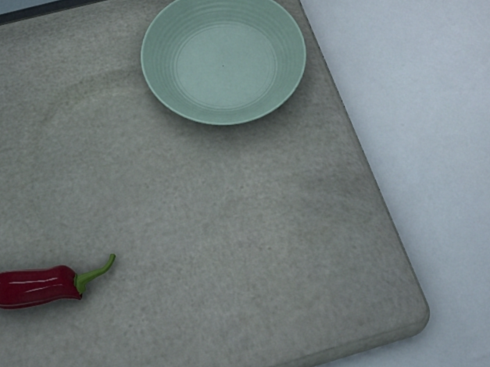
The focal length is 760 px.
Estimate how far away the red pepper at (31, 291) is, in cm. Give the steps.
Physical size ≈ 3.9 cm
Edge pixels: (28, 268), (34, 306)
Size in the image = √((34 - 28)² + (306 - 268)²) = 38 px
Distance from the camera = focal length · physical size / size in the image = 760 · 3.9 / 38 = 78.0 cm
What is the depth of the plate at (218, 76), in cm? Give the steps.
Physical size ≈ 19.5 cm
Edge pixels: (140, 55), (306, 55)
Size in the image = 306 - 140 = 166 px
Distance from the camera = focal length · physical size / size in the image = 760 · 19.5 / 166 = 89.3 cm
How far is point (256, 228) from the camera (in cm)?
83.3
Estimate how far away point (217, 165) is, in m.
0.868
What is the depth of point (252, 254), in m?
0.820
